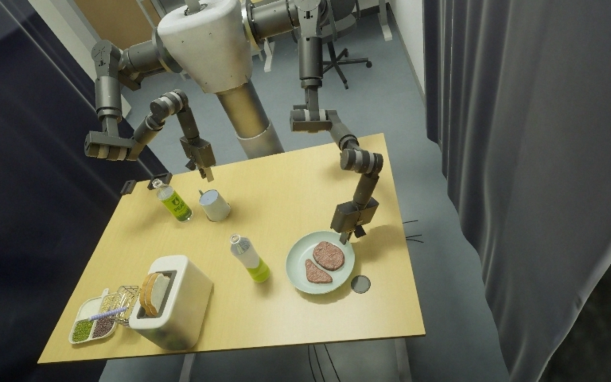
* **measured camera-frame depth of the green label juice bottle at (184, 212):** 1343 millimeters
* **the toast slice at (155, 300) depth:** 922 millimeters
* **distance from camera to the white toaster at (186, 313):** 976 millimeters
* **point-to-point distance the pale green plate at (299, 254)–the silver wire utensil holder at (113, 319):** 605 millimeters
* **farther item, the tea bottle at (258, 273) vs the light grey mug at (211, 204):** the light grey mug
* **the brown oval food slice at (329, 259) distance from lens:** 1054 millimeters
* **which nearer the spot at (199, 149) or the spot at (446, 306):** the spot at (199, 149)
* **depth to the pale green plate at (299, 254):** 1108 millimeters
